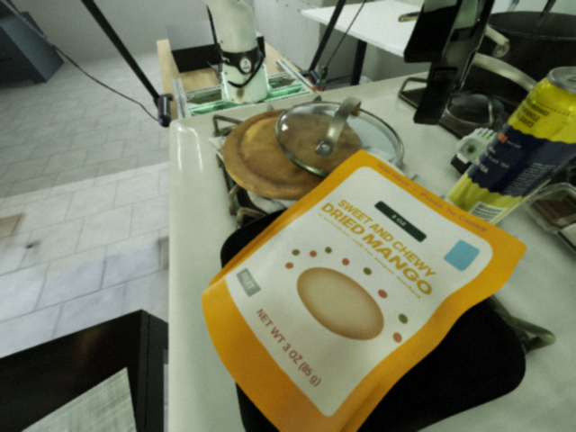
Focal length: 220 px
[request] Guess how far the dark gray pan at 529,82 is from the lens. Report lengths in centimetres.
[reply] approximately 25.8 centimetres
[request] how about the grate at 233,212, is it farther than 14 centimetres from the camera
[reply] yes
[request] closer one? point 198,390 / point 223,30
[reply] point 198,390
